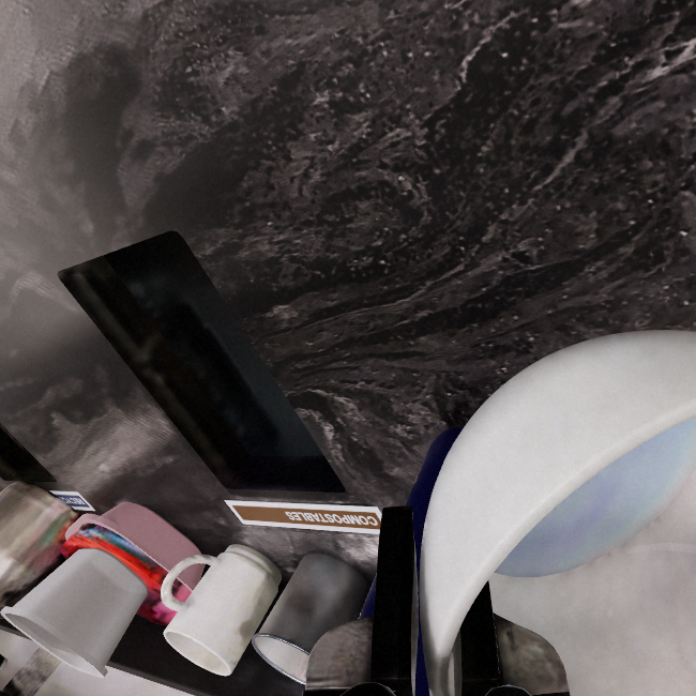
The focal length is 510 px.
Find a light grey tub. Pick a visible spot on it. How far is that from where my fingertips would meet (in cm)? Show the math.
Where the fingertips would meet: at (429, 539), depth ≈ 12.4 cm
Light grey tub: at (112, 594), depth ≈ 52.6 cm
Ahead = object depth − fingertip depth = 52.6 − 12.4 = 40.2 cm
Right of the fingertips ≈ -32.0 cm
Down from the fingertips ≈ 23.9 cm
Total distance = √(ahead² + right² + down²) = √(40.2² + (-32.0)² + 23.9²) = 56.7 cm
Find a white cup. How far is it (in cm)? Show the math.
Pixel: (228, 610)
Edge pixels: (167, 574), (259, 625)
Span in pixels = √((259 − 167)² + (625 − 574)²) = 105 px
True span ≈ 10.3 cm
Distance = focal length × true span ÷ span in pixels = 510 × 10.3 ÷ 105 = 50.0 cm
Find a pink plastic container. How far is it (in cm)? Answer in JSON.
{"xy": [120, 522], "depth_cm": 53.8}
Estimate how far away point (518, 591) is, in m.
0.154
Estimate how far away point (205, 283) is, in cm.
61.6
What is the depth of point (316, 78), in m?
0.227
